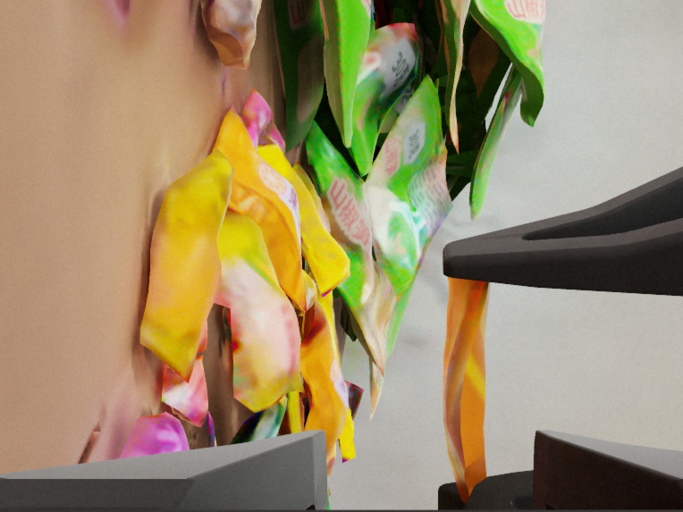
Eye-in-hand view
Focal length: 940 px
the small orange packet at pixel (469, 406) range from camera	16.6 centimeters
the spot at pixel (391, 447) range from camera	92.7 centimeters
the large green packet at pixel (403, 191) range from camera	54.4 centimeters
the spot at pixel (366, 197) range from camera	52.6 centimeters
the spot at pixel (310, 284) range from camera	38.1 centimeters
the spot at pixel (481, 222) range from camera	81.2 centimeters
